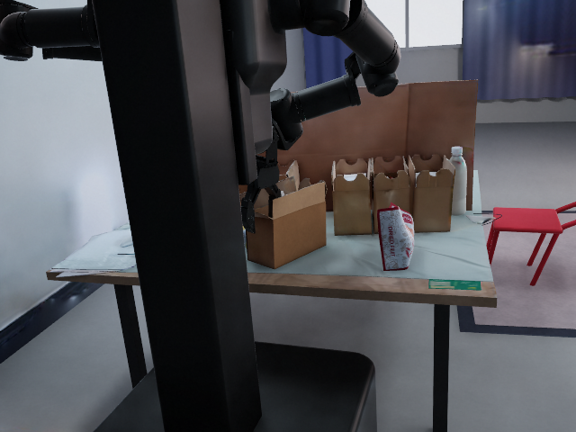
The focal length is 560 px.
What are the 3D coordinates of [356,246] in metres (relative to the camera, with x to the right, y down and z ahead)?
(0.199, 0.087, 1.609)

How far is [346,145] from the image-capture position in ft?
6.217

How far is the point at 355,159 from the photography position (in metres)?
1.898

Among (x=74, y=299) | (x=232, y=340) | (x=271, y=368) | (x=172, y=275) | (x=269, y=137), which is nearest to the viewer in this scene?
(x=172, y=275)

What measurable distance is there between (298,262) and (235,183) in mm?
505

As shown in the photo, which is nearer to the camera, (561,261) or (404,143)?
(404,143)

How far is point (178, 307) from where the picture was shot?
3.338 ft

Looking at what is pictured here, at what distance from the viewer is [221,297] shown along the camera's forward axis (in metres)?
1.033

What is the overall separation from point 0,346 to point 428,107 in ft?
5.958

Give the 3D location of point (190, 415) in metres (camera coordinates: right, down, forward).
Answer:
(-0.192, 0.392, 1.093)

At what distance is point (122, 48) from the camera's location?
0.888 m

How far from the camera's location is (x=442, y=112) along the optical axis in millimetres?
1793

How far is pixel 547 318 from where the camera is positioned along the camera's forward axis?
216.7 cm

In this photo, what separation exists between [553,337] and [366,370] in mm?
1021

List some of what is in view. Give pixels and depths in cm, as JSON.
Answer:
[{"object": "packet", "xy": [395, 247], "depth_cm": 140.2}]

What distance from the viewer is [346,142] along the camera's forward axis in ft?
6.211

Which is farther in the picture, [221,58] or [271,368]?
[271,368]

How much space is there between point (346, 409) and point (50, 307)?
164.5 cm
